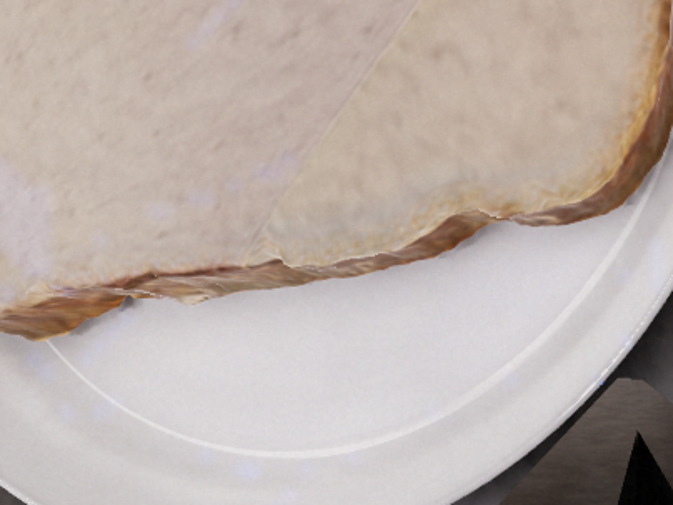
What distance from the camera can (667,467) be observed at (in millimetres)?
82

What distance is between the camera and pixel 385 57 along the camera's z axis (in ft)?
0.524

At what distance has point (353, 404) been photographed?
17.8cm

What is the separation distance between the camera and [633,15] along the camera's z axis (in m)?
0.139

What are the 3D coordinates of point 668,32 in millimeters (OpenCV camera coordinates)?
(48, -32, 136)

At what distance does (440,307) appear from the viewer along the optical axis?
0.559 ft

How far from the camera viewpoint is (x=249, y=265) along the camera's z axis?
6.68 inches

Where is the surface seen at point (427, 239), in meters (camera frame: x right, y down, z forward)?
(0.015, -0.002, 0.159)

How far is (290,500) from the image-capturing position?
175 mm

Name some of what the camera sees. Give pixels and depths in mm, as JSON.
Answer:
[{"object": "bread slice", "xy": [319, 39], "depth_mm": 167}]

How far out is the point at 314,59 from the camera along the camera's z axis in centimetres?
16.7
